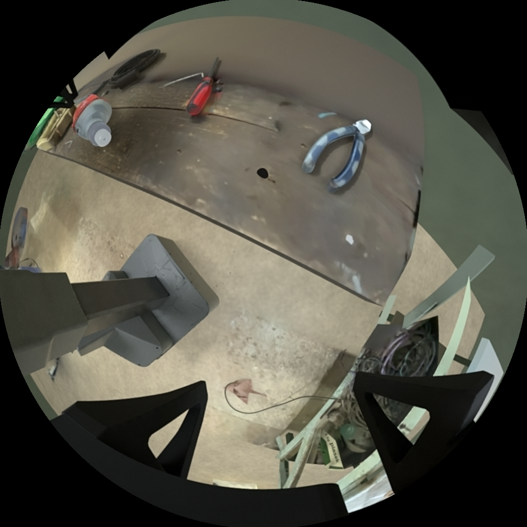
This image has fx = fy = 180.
**Question:** Relative to where the hand is now, is the spot at pixel (199,90) left or right?
**Answer:** Left.

**Question:** Based on the hand-eye camera, up or down to aim at the spot at pixel (199,90)?
**Answer:** Up.

**Question:** left shift needed to align gripper with the spot at pixel (344,132)?
**Answer:** No.

**Question:** How far are the fingers' ends from the spot at pixel (340,127)? In centimetres, please.
**Answer:** 28.0 cm.

**Question:** Camera frame question: should the TCP go up or down to point at the spot at pixel (344,132)?
**Answer:** Up.

**Question:** After going 5 cm forward, am I still short of the spot at pixel (344,132)?
**Answer:** Yes.

